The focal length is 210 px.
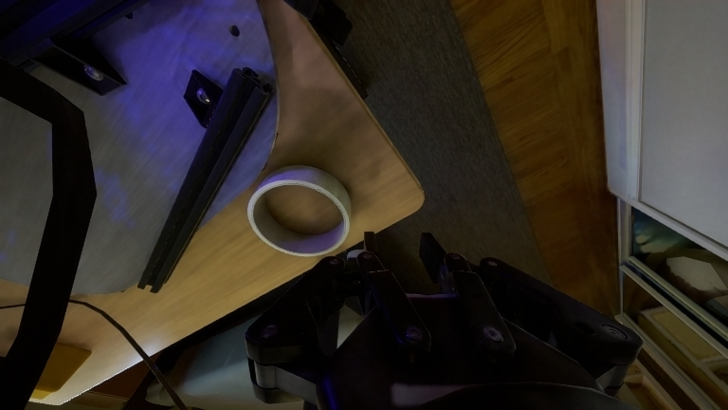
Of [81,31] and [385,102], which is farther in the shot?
[385,102]

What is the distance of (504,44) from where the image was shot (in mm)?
738

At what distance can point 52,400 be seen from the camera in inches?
23.42

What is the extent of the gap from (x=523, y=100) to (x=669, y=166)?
55.2 centimetres

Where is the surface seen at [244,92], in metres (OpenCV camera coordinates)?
(-0.072, -0.067, 0.126)

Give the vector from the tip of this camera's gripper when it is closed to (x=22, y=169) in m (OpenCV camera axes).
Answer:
(-0.302, -0.060, 0.000)

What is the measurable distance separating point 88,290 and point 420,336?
429 millimetres

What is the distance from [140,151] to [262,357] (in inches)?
7.49

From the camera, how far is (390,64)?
0.766 meters

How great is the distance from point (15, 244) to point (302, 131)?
0.338 m

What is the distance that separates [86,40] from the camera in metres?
0.121

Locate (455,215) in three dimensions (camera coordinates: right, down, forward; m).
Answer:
(0.514, 0.061, 1.181)

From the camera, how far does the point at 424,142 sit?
0.937m

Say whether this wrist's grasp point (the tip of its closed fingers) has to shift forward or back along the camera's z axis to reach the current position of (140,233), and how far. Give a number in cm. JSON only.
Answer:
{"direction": "forward", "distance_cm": 4.2}

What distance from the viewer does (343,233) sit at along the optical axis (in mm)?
188

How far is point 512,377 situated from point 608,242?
6.415 ft

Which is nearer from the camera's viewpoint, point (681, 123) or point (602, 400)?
point (602, 400)

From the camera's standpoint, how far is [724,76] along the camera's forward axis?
52.4 cm

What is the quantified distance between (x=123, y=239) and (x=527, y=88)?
117.6 centimetres

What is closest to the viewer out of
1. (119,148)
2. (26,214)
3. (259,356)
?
(259,356)

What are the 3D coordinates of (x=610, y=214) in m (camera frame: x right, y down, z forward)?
(1.391, 0.051, 1.185)

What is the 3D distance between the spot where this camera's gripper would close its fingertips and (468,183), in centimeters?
103.1

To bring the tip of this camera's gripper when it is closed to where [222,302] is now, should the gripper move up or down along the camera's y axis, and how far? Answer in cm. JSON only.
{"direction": "down", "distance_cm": 10.7}

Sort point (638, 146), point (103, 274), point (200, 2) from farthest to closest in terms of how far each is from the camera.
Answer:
point (638, 146), point (103, 274), point (200, 2)

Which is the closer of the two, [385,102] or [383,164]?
[383,164]

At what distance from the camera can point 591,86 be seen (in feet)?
2.679

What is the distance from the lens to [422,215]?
1180 millimetres
